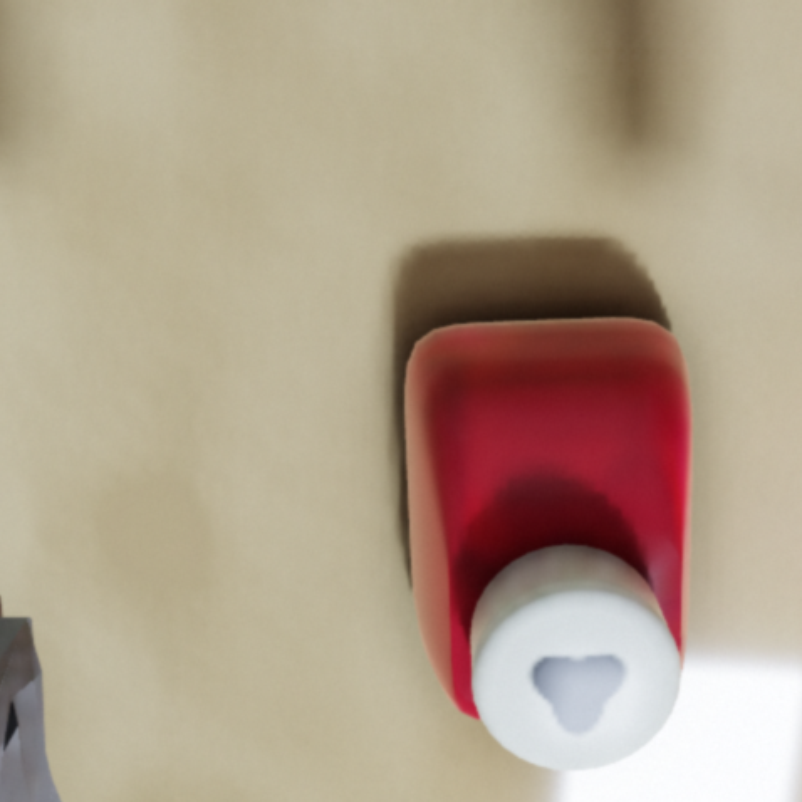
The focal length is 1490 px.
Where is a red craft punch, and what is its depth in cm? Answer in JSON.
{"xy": [542, 653], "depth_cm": 10.8}
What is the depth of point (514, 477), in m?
0.115
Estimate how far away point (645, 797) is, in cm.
14.8
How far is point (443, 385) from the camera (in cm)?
11.9
